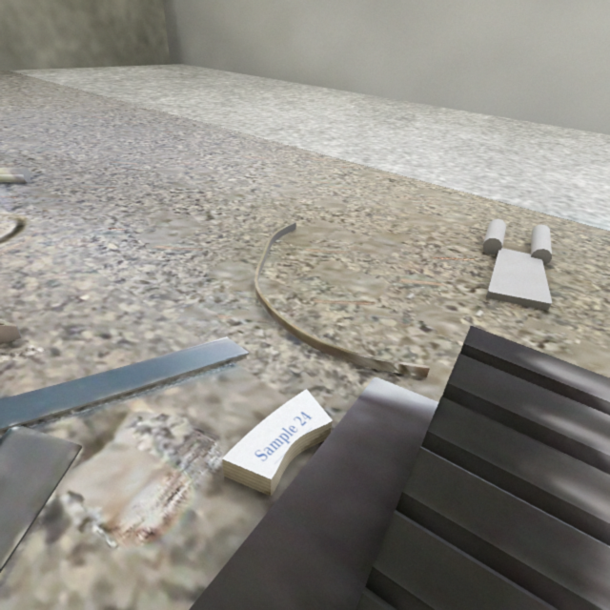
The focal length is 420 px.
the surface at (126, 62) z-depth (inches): 57.7
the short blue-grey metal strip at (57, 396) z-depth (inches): 8.3
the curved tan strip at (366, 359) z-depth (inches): 9.5
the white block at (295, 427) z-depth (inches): 7.5
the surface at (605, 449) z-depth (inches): 5.4
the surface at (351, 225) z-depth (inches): 16.3
